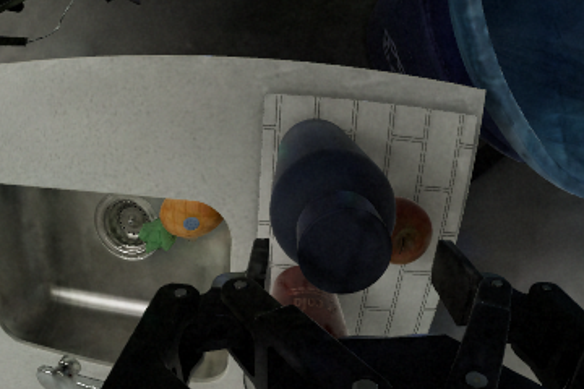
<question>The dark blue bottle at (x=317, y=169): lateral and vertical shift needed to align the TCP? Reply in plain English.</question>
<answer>15 millimetres to the left and 30 millimetres up to line up with the dark blue bottle at (x=317, y=169).</answer>
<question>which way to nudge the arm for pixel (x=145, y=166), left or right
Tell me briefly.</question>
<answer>Pretty sure it's left.</answer>
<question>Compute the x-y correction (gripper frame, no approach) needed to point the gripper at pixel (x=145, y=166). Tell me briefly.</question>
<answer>Move 180 millimetres to the left and 13 millimetres down.</answer>
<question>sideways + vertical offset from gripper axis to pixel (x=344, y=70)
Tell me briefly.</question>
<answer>Move 23 millimetres to the right and 84 millimetres up.</answer>
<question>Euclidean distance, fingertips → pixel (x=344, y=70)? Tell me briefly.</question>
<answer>234 millimetres.</answer>
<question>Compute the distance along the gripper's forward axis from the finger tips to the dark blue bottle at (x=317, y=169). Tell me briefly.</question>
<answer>Approx. 29 millimetres.</answer>
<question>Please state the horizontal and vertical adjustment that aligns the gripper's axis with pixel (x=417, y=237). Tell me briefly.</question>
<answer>Shift 91 millimetres to the right and 63 millimetres down.</answer>
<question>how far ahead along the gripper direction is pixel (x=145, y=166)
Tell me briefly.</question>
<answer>Close to 217 millimetres.</answer>
